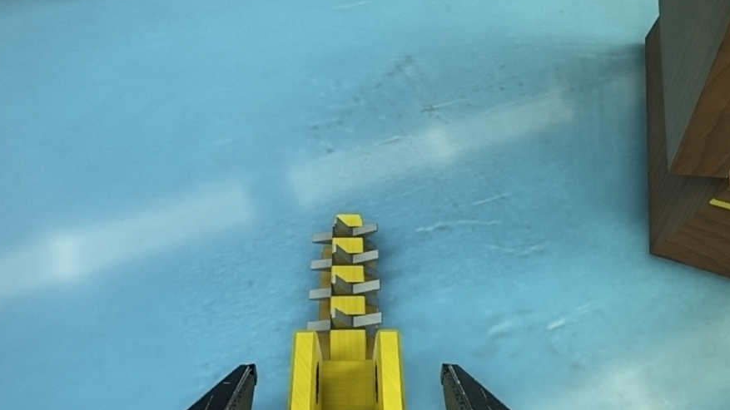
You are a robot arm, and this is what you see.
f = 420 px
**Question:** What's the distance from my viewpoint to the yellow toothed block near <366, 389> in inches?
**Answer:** 4.1in

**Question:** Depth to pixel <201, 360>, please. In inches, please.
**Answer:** 5.4in

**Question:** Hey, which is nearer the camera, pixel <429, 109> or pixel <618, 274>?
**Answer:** pixel <618, 274>

